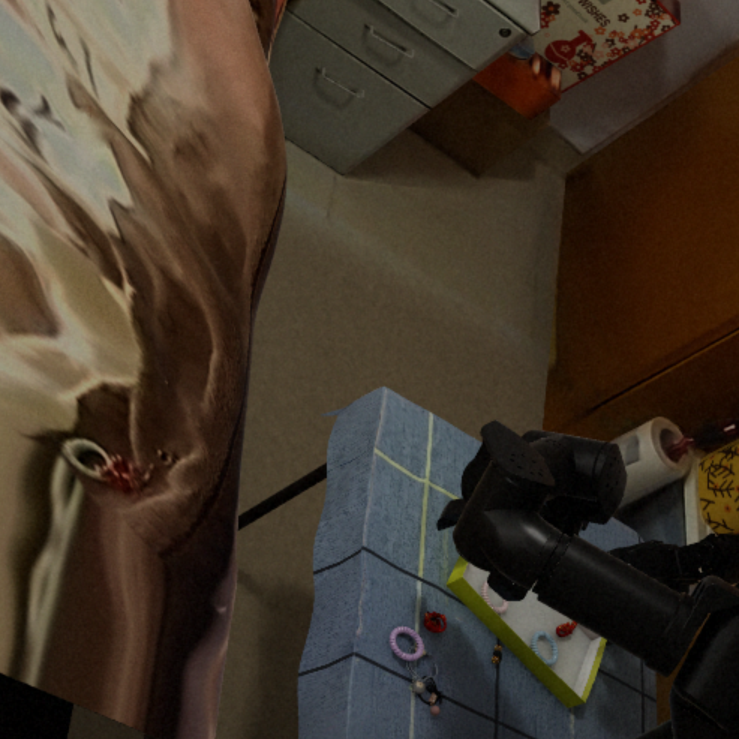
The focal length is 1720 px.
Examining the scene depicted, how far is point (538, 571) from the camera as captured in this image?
189.4 cm

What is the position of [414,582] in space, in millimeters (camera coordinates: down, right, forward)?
(313, 66, 2539)

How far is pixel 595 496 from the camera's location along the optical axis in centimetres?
215.6

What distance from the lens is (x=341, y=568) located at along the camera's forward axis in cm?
251.6

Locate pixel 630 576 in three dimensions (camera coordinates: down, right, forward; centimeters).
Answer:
(22.7, 28.6, 189.1)

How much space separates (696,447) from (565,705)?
1.174 metres

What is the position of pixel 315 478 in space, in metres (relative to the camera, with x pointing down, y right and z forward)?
(0.178, -0.088, 2.803)

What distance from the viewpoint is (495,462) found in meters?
1.935

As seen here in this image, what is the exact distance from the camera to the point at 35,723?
2355mm

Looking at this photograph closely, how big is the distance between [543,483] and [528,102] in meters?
2.064

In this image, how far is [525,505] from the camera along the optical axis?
6.322 feet

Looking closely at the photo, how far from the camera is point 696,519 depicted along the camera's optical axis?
3.643 m

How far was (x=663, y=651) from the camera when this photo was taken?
186.9 cm

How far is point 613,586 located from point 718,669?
0.466 ft

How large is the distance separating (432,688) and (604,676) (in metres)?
0.399

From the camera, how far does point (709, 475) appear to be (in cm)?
366.1
